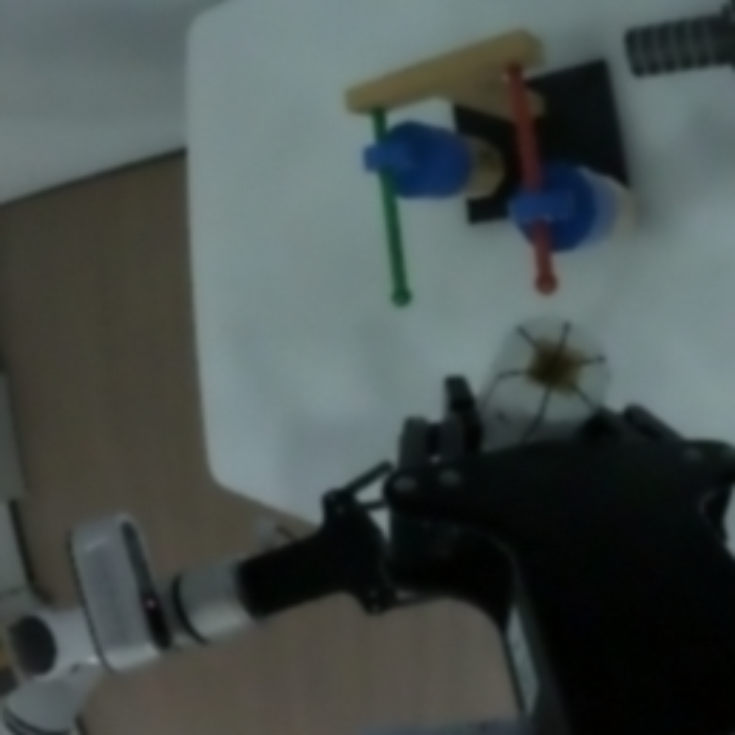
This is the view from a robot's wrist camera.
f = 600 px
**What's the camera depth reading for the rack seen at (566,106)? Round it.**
38 centimeters

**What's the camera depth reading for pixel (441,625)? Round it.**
157 centimeters

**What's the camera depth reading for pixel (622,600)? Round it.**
9 centimeters

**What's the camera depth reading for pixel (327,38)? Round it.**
51 centimeters

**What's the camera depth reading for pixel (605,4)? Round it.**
35 centimeters

